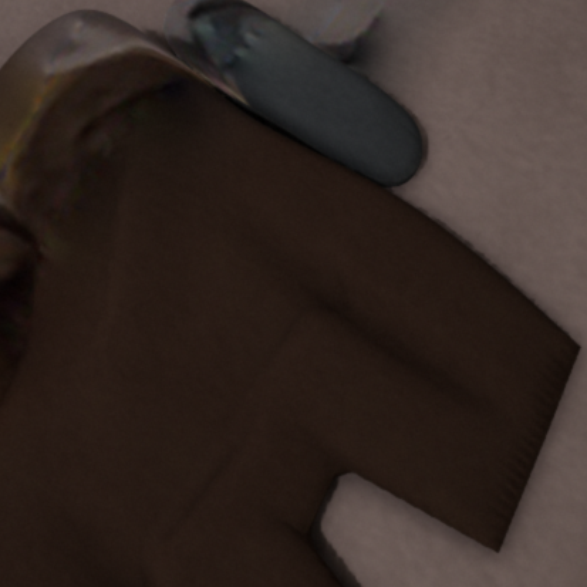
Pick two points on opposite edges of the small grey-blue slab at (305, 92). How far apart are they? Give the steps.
Actual size ~ 16.6 cm
Endpoints: (170, 6), (419, 166)
Size in the image = sqrt((419 - 170)**2 + (166 - 6)**2) = 296 px
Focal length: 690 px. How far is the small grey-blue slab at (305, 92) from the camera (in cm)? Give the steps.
Depth = focal length * actual size / size in the image = 690 * 16.6 / 296 = 38.7 cm
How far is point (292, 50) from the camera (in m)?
0.385
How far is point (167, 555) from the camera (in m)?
0.321
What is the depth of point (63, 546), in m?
0.321
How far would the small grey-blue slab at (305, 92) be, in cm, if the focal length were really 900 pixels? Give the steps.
Depth = focal length * actual size / size in the image = 900 * 16.6 / 296 = 50.5 cm
